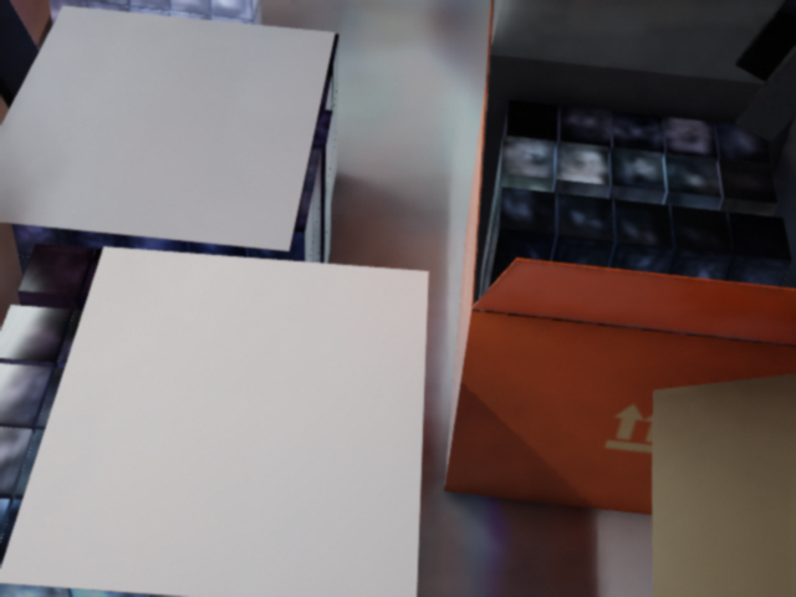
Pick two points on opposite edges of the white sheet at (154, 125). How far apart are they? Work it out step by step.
Actual span: about 20.9 cm
Edges: (8, 111), (312, 141)
Span in pixels = sqrt((312 - 8)^2 + (141 - 111)^2) = 305 px
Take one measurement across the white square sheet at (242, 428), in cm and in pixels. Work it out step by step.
Actual span: about 20.1 cm
Edges: (49, 414), (422, 441)
Span in pixels = sqrt((422 - 49)^2 + (441 - 414)^2) = 374 px
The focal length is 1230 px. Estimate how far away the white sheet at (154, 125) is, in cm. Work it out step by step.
Distance from the camera = focal length * actual span / span in pixels = 1230 * 20.9 / 305 = 84.3 cm
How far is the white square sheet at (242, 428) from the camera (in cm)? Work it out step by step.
Distance from the camera = focal length * actual span / span in pixels = 1230 * 20.1 / 374 = 66.1 cm
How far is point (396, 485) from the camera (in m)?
0.642
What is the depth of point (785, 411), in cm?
63.1
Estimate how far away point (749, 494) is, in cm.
60.2
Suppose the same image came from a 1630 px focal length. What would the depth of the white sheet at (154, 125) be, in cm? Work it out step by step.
Distance from the camera = focal length * actual span / span in pixels = 1630 * 20.9 / 305 = 111.7 cm
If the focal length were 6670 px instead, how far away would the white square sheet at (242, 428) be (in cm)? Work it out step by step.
Distance from the camera = focal length * actual span / span in pixels = 6670 * 20.1 / 374 = 358.5 cm
